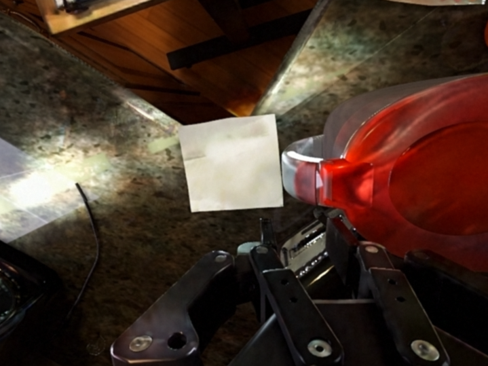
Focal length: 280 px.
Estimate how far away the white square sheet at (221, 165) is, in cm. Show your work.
Real span ≈ 16.0 cm
Edge pixels: (185, 169), (279, 159)
Apparent span = √((279 − 185)² + (169 − 159)²) = 95 px
Distance from the camera = focal length × real span / apparent span = 280 × 16.0 / 95 = 47.2 cm
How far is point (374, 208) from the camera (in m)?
0.198
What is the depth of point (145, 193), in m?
0.501
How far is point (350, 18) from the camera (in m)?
0.382
